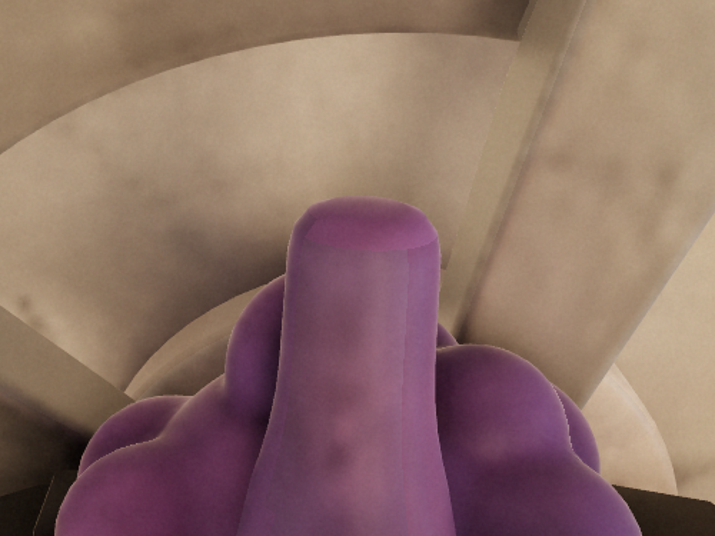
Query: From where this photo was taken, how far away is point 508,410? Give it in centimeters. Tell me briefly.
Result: The camera sees point 508,410 at a depth of 10.2 cm.
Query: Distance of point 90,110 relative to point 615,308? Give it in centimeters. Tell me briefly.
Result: Straight-line distance, point 615,308 to point 90,110: 4.7 cm.
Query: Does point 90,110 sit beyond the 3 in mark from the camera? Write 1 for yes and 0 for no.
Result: 1
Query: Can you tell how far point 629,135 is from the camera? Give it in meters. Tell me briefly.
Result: Point 629,135 appears at a camera distance of 0.110 m.
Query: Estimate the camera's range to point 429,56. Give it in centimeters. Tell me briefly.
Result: The depth of point 429,56 is 13.3 cm.
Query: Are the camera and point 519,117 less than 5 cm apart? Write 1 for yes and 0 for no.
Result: 0
